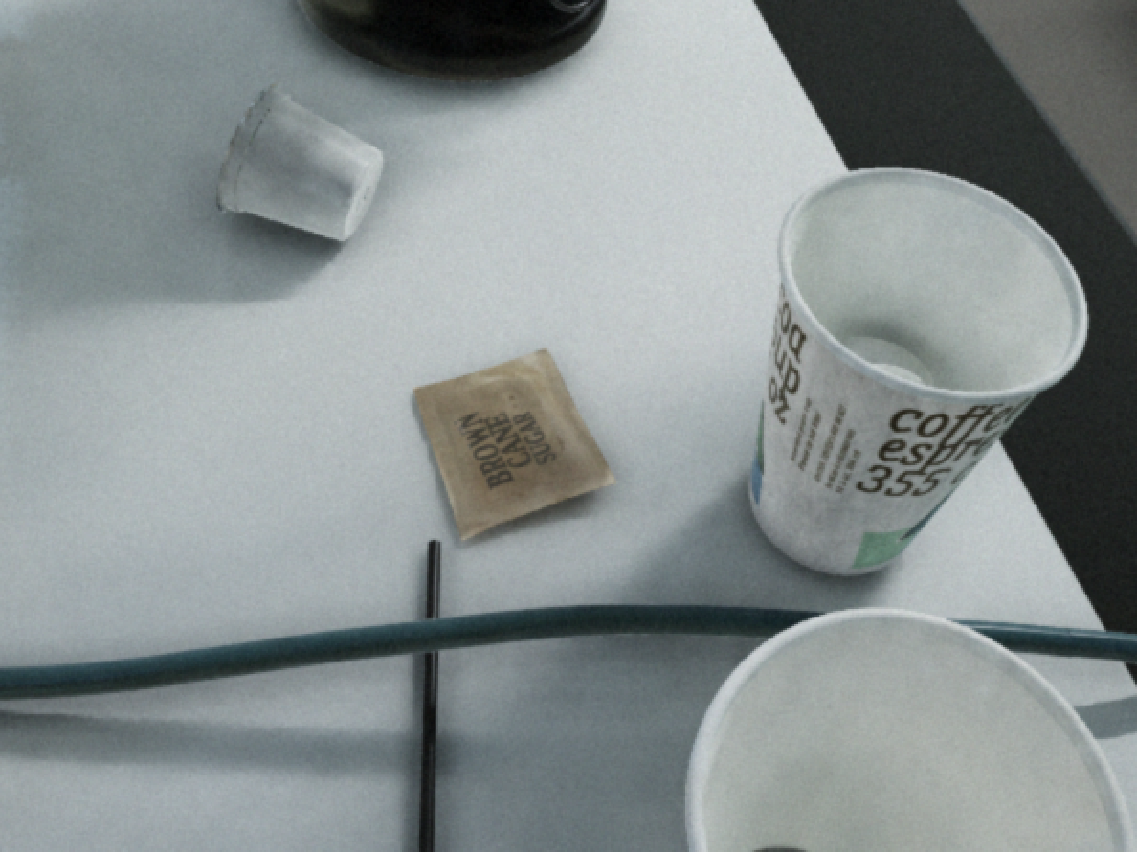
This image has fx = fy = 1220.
Prompt: I'm curious how wide the brown sugar packet is.
Response: It measures about 0.050 m.

Prompt: how long is the coffee cup seen at [845, 232]
Response: Probably 0.120 m.

Prompt: Do you know how wide the coffee cup seen at [845, 232] is?
Response: I'd put it at 0.078 m.

Prompt: Does the tipped pod seen at [334, 167] have a width larger than 0.03 m?
Response: Yes.

